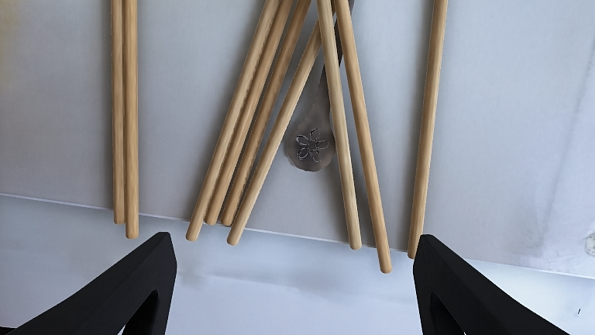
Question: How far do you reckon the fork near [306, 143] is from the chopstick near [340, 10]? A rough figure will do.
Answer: About 7 cm.

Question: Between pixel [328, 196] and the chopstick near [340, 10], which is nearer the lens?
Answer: The chopstick near [340, 10].

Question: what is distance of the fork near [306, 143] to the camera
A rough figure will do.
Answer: About 22 cm.

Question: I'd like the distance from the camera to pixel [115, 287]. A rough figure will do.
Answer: About 8 cm.

